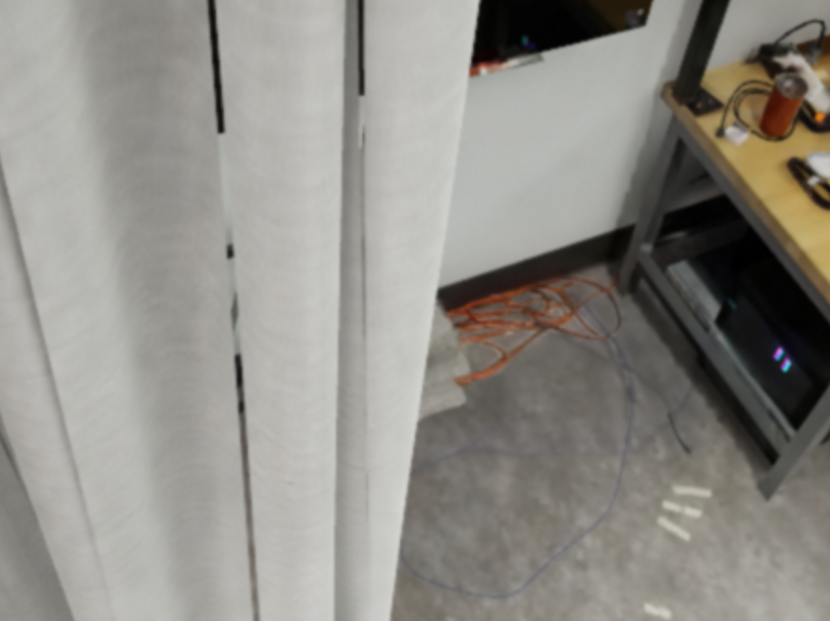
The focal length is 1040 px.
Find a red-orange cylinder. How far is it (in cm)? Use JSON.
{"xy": [783, 89], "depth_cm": 254.6}
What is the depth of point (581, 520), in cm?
288.9
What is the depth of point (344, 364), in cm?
82.9
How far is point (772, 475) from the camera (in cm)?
295.6
